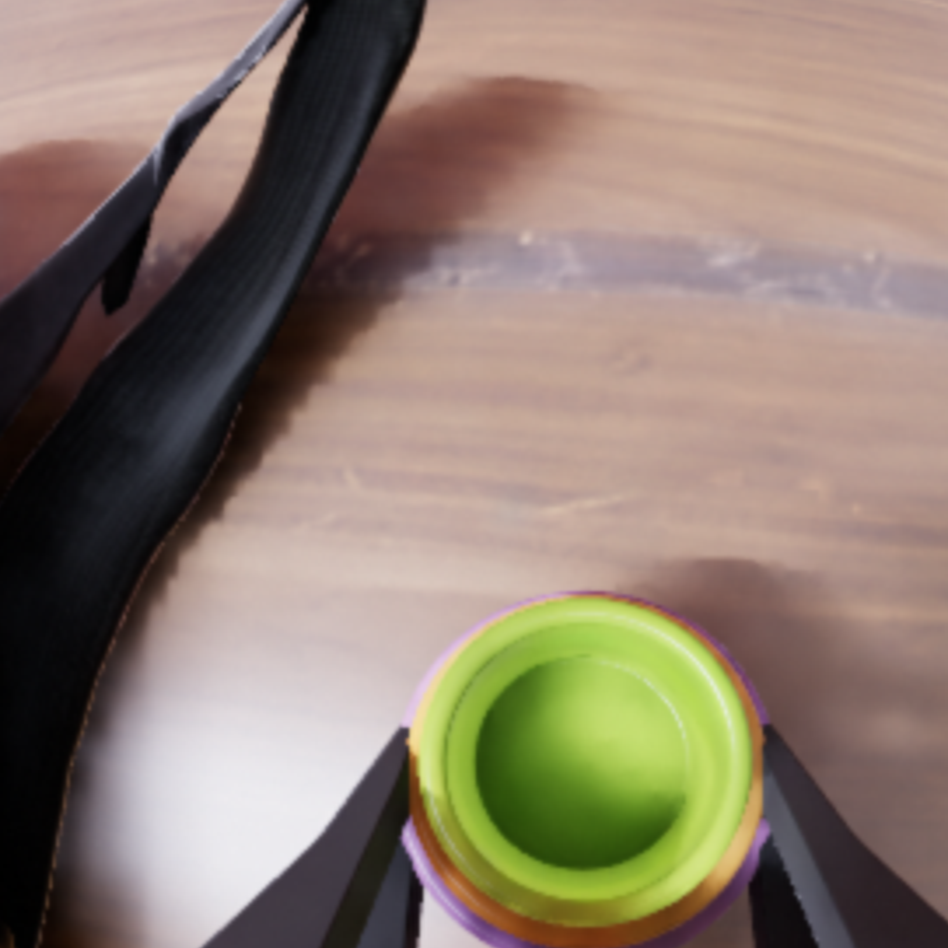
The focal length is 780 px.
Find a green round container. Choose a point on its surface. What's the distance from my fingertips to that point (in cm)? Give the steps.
Where the fingertips would meet: at (586, 744), depth ≈ 13.0 cm
Green round container: at (613, 813), depth ≈ 14.0 cm
Ahead = object depth - fingertip depth = 14.0 - 13.0 = 1.0 cm
Right of the fingertips ≈ 0.5 cm
Down from the fingertips ≈ 1.6 cm
Total distance = √(ahead² + right² + down²) = √(1.0² + 0.5² + 1.6²) = 2.0 cm
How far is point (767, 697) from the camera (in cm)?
18.0
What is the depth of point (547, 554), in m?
0.186
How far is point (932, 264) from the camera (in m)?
0.202
